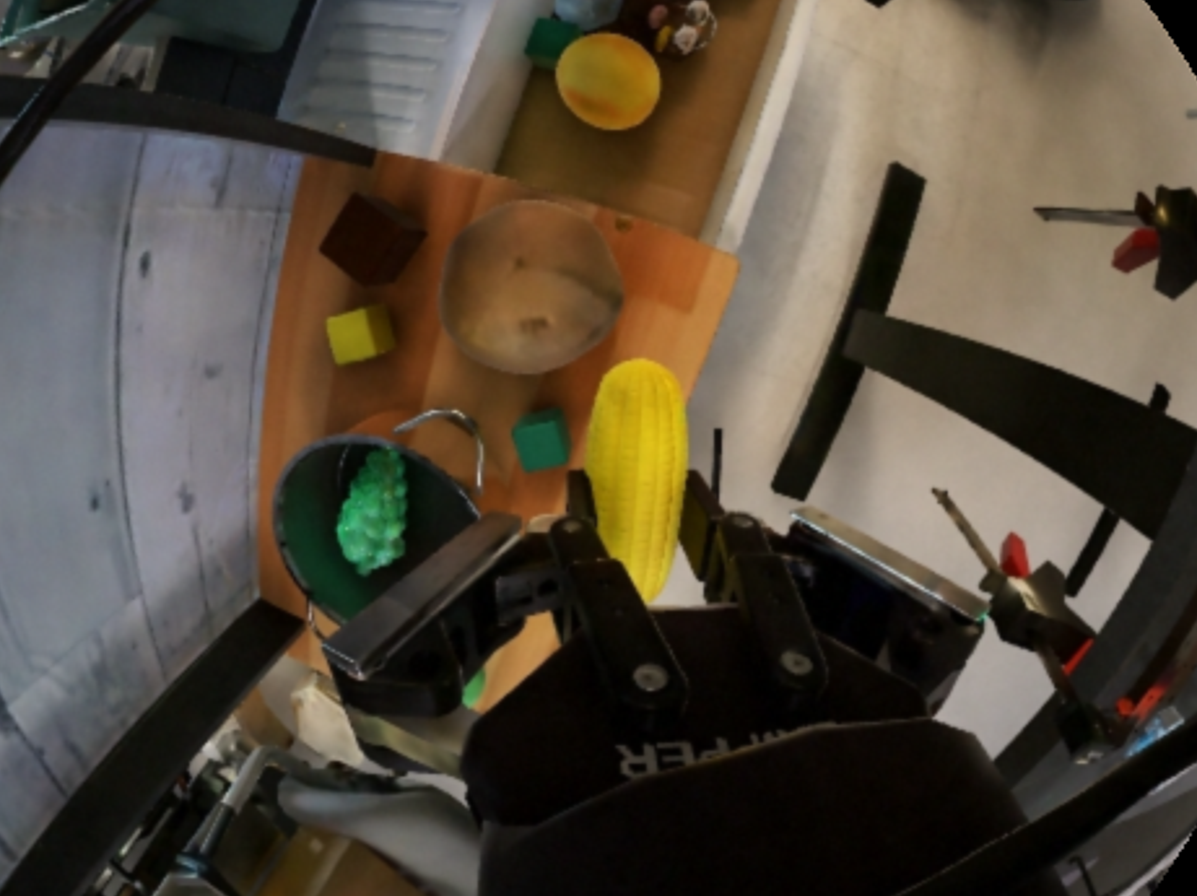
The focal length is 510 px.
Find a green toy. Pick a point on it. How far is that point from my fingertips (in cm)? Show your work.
Where the fingertips would meet: at (631, 490), depth ≈ 17.3 cm
Green toy: at (536, 437), depth ≈ 25.1 cm
Forward = object depth - fingertip depth = 25.1 - 17.3 = 7.8 cm
Right of the fingertips ≈ -3.5 cm
Down from the fingertips ≈ -2.0 cm
Total distance = √(forward² + right² + down²) = √(7.8² + (-3.5)² + (-2.0)²) = 8.8 cm
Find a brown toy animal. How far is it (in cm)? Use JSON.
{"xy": [666, 19], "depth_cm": 22.9}
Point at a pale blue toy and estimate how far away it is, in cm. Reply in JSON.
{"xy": [595, 1], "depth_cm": 23.2}
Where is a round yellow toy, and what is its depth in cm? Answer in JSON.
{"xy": [590, 81], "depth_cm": 24.2}
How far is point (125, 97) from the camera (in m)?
0.09
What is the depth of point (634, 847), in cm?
3.5
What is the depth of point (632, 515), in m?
0.15
